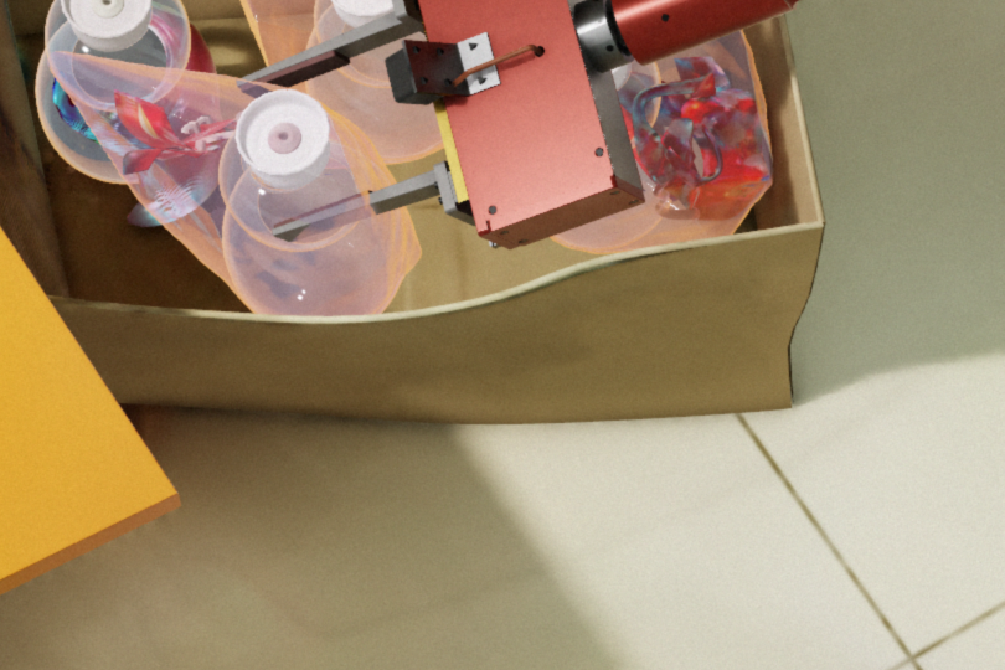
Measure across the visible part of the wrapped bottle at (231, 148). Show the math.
Real size ≈ 18.3 cm
Edges: (145, 64), (390, 302)
Size in the image = sqrt((390 - 145)^2 + (302 - 64)^2) = 342 px
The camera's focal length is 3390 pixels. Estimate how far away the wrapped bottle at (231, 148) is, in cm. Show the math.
Distance = focal length * real size / size in the image = 3390 * 18.3 / 342 = 181.4 cm
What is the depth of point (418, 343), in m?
1.703
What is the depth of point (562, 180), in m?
1.612
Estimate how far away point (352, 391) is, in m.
1.787
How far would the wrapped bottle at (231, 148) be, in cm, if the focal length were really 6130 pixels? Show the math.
Distance = focal length * real size / size in the image = 6130 * 18.3 / 342 = 328.0 cm
